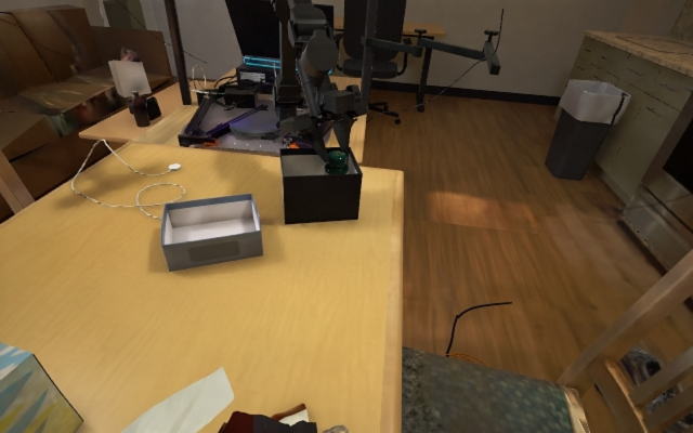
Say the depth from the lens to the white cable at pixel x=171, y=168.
Approximately 34.8 inches
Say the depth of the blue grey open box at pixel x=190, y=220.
Approximately 27.7 inches
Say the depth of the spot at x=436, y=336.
Approximately 57.8 inches
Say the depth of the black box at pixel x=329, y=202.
Approximately 28.4 inches
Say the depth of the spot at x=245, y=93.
Approximately 52.2 inches
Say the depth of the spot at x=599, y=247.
Approximately 79.0 inches
